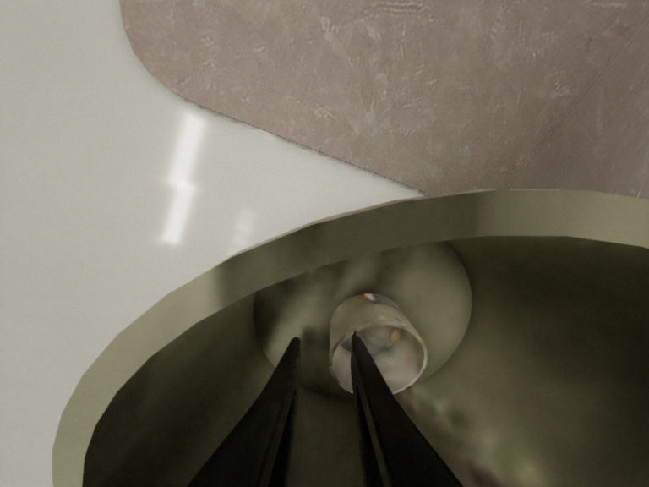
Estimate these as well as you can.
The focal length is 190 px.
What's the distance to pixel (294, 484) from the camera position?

8.8 centimetres

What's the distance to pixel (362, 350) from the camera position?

8.0 centimetres

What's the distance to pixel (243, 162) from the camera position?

8.6 centimetres

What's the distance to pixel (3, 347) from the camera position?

11.6 centimetres

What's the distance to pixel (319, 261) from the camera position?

2.2 centimetres

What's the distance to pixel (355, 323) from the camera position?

8.4 centimetres

